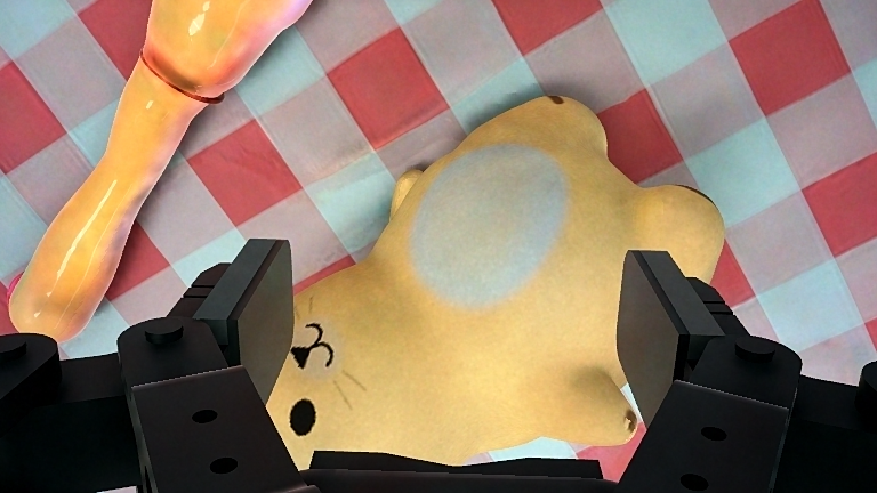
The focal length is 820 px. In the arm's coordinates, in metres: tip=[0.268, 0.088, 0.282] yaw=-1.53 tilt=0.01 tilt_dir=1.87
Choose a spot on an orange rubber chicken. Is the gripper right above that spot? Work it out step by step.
Orange rubber chicken: pixel (67, 279)
Spot straight below the gripper: (462, 83)
Error right in the image ≈ -0.178 m
Error up in the image ≈ -0.088 m
Image right, in the arm's axes = (cos(yaw), sin(yaw)) = (cos(-1.53), sin(-1.53)) = (0.041, -0.999)
Image up, in the arm's axes = (-sin(yaw), cos(yaw)) = (0.999, 0.041)
Move = error right × image right + error up × image up = -0.178 × (0.041, -0.999) + (-0.088) × (0.999, 0.041) = (-0.095, 0.174) m
Goal = tip + move = (0.268, 0.088) + (-0.095, 0.174) = (0.173, 0.262) m
Length of the move = √((-0.095)² + 0.174²) = 0.198 m
Lined up (within 0.02 m)? 0.198 ≥ 0.02, so no
